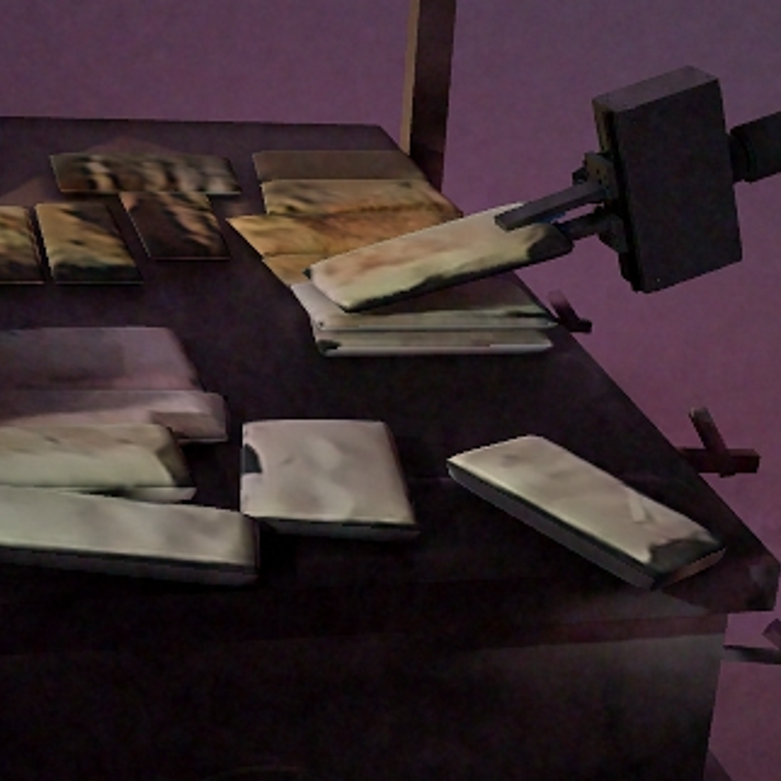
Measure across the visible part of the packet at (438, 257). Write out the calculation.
Physical size: about 17.3 cm
Edges: (320, 290), (554, 225)
Size in pixels = sqrt((554 - 320)^2 + (290 - 225)^2) = 243 px
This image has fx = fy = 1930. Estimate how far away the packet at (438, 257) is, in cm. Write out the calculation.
Depth = focal length * physical size / size in pixels = 1930 * 17.3 / 243 = 137.4 cm
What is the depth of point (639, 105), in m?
1.363
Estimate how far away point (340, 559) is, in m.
1.057
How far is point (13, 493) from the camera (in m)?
1.050
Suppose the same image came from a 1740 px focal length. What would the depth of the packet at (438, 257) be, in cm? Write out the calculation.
Depth = focal length * physical size / size in pixels = 1740 * 17.3 / 243 = 123.9 cm
